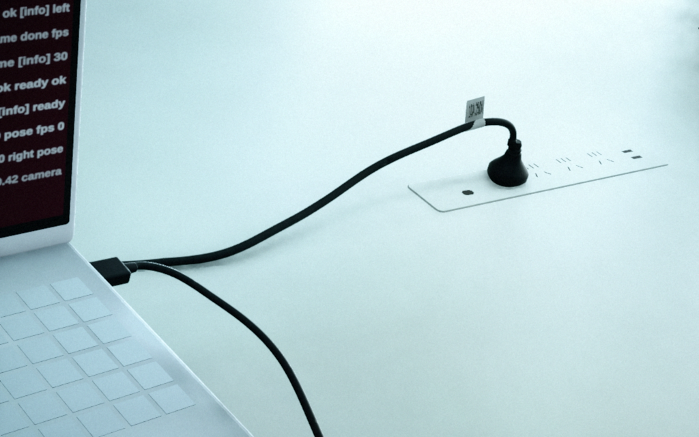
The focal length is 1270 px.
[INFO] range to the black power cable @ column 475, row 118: 41 in
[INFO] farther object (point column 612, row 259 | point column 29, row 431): point column 612, row 259
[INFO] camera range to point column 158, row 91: 44 in
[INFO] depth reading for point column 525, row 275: 38 in
